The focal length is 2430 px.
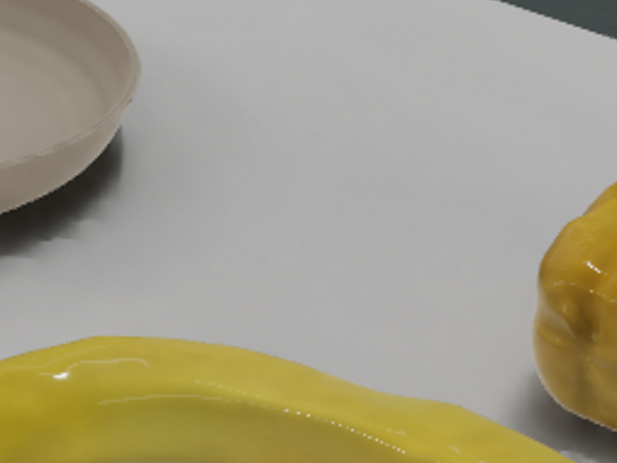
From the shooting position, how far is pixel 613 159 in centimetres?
82.0

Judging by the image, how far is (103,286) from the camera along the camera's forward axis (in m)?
0.71

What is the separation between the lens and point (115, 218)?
75.4cm

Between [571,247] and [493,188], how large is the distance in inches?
5.98

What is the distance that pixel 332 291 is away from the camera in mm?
716

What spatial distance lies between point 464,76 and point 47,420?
335mm

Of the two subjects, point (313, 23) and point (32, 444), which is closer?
point (32, 444)

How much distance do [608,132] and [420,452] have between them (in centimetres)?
29.5

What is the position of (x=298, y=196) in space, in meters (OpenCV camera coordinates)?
(-0.003, -0.011, 0.777)

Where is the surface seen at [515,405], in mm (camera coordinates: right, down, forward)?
(56, 47, 660)

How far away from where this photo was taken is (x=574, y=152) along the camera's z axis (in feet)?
2.70

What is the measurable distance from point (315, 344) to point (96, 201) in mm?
113

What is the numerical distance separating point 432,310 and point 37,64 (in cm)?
20.3

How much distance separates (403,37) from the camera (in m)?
0.92

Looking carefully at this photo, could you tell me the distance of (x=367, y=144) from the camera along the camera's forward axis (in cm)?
81.9

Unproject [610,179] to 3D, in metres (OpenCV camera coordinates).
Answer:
(0.100, -0.017, 0.805)

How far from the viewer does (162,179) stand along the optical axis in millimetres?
783

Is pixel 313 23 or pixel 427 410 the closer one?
pixel 427 410

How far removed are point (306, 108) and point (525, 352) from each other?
0.19 m

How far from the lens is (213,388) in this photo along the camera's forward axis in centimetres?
59.1
